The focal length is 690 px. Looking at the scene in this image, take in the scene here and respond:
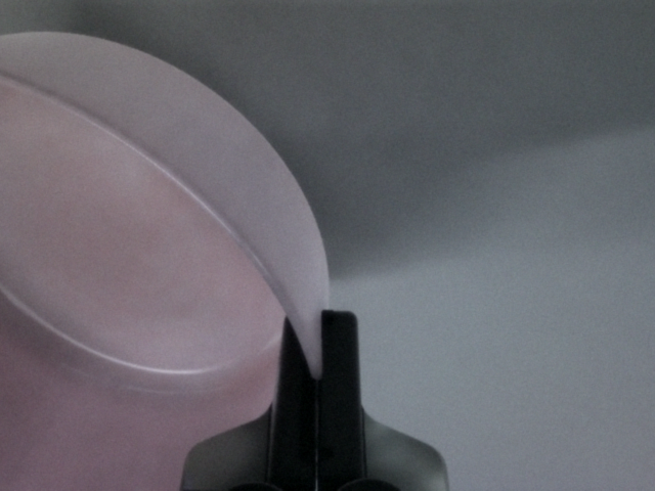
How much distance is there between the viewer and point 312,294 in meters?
0.119

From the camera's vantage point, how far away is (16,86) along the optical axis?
0.303 feet

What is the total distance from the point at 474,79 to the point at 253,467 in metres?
0.104

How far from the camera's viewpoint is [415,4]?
0.154m

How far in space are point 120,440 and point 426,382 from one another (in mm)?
93

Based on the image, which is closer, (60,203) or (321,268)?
(321,268)

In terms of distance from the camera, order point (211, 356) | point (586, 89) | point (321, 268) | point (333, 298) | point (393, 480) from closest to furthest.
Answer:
point (393, 480)
point (321, 268)
point (586, 89)
point (211, 356)
point (333, 298)

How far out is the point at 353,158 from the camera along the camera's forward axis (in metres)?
0.179

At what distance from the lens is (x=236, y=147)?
118 millimetres

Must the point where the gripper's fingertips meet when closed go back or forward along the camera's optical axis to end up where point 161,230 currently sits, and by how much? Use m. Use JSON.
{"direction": "forward", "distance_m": 0.026}

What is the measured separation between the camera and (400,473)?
0.325ft

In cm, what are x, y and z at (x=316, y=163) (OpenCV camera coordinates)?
(-0.3, -2.2, 18.2)

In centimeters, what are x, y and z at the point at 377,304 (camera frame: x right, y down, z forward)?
(1.5, 1.7, 20.4)

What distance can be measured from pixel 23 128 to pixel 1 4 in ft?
0.159

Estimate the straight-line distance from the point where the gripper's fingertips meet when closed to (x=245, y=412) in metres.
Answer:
0.046

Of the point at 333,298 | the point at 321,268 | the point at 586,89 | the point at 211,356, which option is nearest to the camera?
the point at 321,268

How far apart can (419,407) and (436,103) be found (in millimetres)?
104

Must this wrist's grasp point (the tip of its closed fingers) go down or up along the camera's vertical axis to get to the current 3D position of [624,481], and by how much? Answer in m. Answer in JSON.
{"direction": "down", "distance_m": 0.056}

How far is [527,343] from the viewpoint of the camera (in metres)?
0.199

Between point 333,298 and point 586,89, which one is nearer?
point 586,89

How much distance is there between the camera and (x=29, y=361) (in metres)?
0.183

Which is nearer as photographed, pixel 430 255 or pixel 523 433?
pixel 430 255

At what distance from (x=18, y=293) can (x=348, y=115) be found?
0.320ft

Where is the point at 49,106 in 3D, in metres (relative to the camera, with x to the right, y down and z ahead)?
(-0.059, -0.029, 0.145)

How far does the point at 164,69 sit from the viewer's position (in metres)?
0.124

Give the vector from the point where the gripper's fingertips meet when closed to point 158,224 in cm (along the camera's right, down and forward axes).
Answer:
(-3.7, -2.5, 2.5)
